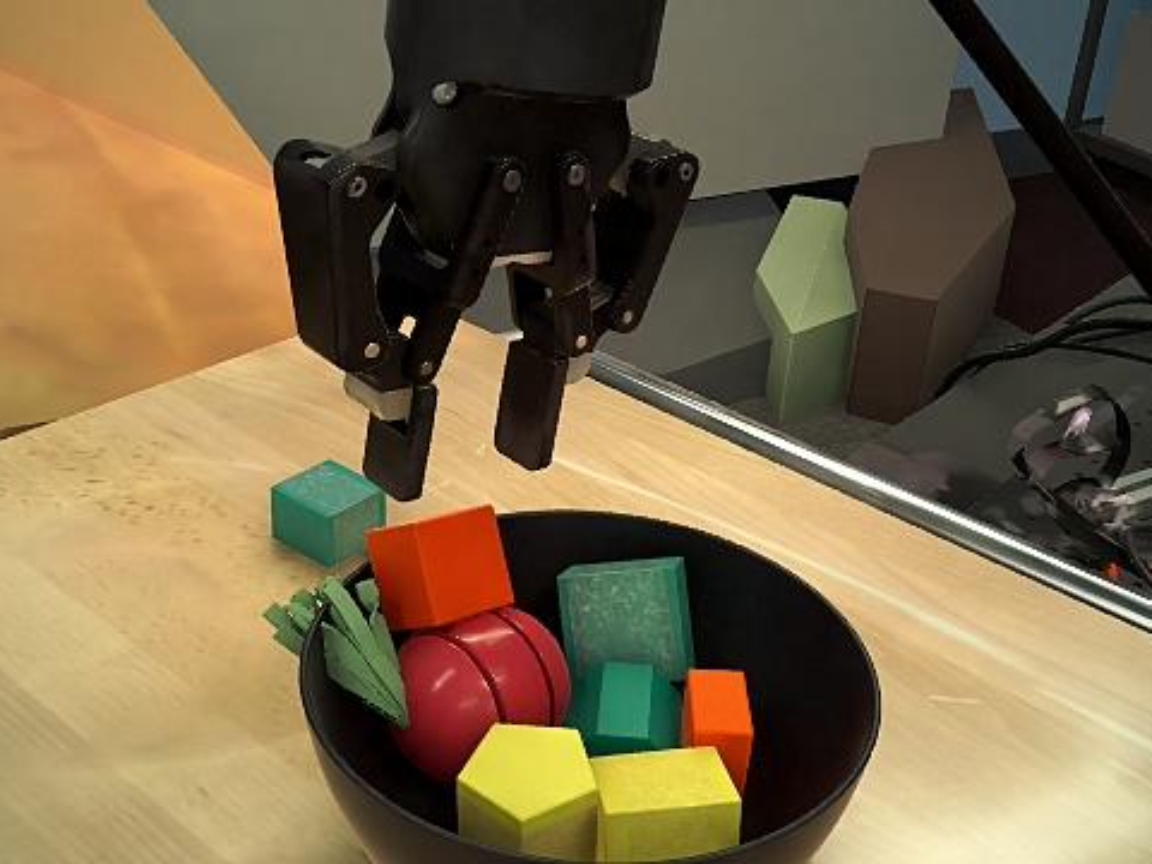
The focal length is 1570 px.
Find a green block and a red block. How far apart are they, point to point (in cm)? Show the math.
Green block: pixel (596, 601), depth ≈ 51.3 cm
Red block: pixel (459, 579), depth ≈ 48.9 cm
Offset across the image ≈ 4.4 cm
Depth offset = 51.3 - 48.9 = 2.4 cm
Distance = sqrt(offset across the image^2 + depth offset^2) = sqrt(4.4^2 + 2.4^2) = 5.0 cm
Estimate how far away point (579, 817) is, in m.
0.449
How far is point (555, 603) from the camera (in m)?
0.545
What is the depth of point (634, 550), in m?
0.540
